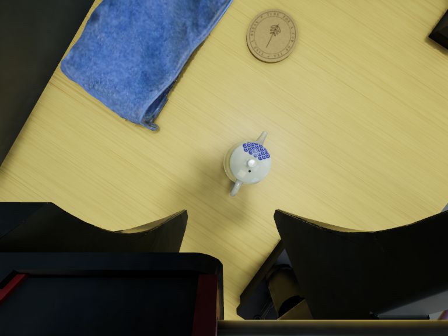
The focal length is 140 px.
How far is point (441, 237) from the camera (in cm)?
3.6
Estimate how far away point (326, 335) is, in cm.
2.0
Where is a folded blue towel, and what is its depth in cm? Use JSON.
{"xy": [110, 62], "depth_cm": 24.5}
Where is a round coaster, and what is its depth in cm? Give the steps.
Position in the image: (268, 32)
Edge pixels: (259, 61), (284, 11)
Apparent size = √((284 − 259)² + (61 − 11)²) = 56 px
Physical size ≈ 10.0 cm
Distance = focal length × physical size ÷ apparent size = 140 × 10.0 ÷ 56 = 25.0 cm
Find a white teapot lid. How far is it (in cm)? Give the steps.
Position in the image: (252, 164)
Edge pixels: (229, 163), (271, 163)
Apparent size = 271 − 229 = 42 px
Physical size ≈ 6.3 cm
Distance = focal length × physical size ÷ apparent size = 140 × 6.3 ÷ 42 = 21.0 cm
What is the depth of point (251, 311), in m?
0.267
